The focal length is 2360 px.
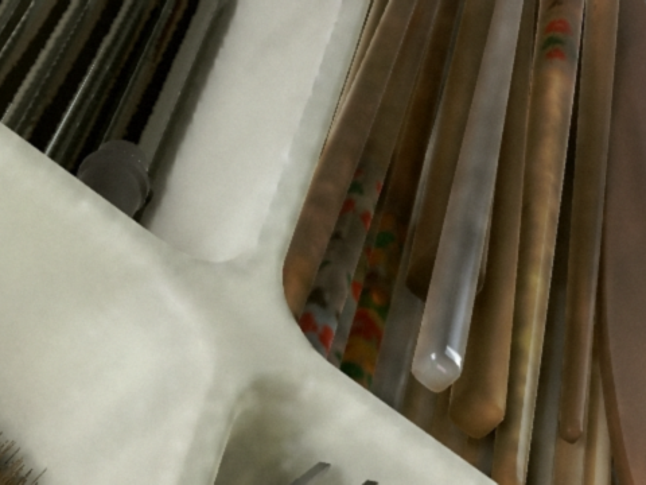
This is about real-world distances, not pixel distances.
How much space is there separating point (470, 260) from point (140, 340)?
107mm

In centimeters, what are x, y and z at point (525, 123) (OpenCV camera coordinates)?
(3.9, -2.3, 45.0)

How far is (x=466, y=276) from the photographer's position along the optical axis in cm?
37.3

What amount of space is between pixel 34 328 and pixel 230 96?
0.287 feet

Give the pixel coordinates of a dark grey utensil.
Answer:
(178,28)

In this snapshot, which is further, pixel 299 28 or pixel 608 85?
pixel 608 85

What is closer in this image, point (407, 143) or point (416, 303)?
point (416, 303)

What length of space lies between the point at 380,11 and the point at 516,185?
4.9 cm

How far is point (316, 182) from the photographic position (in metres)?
0.387

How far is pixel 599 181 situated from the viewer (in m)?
0.456

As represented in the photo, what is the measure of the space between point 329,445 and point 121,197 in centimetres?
6.6

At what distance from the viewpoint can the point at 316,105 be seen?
12.85 inches

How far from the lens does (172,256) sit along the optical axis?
282 millimetres

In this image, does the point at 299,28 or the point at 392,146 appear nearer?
the point at 299,28

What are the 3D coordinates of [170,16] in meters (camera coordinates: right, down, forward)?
(-0.025, -0.037, 0.385)

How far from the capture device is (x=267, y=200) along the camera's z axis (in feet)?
1.001

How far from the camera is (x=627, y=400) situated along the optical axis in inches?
16.14

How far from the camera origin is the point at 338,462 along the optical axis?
11.43 inches
